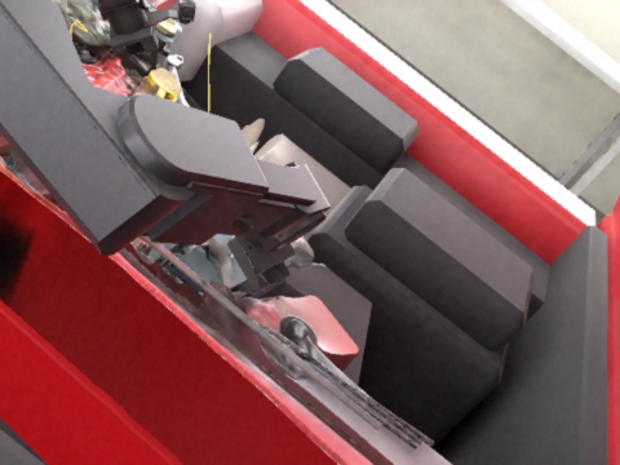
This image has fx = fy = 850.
- What's the depth of pixel (593, 354) in this frame?
A: 28cm
B: 48cm
C: 82cm
D: 141cm
- D: 141cm
- Please report the distance between the lens and pixel (457, 277).
A: 324cm
B: 153cm
C: 222cm
- B: 153cm
- Which is further into the scene, pixel (441, 376) or pixel (419, 138)?
A: pixel (419, 138)
B: pixel (441, 376)
- A: pixel (419, 138)
- Okay, pixel (478, 213) versus pixel (277, 218): which one's closer to the camera?
A: pixel (478, 213)
B: pixel (277, 218)
- B: pixel (277, 218)
- What's the camera depth reading for pixel (306, 74)?
A: 181cm
B: 257cm
- A: 181cm
- Using depth, how far is pixel (593, 354) from pixel (277, 218)?
A: 18cm
B: 47cm
C: 29cm
D: 77cm
- D: 77cm
- How far is pixel (419, 138) to pixel (478, 213)?
A: 23cm
B: 46cm
- A: 23cm
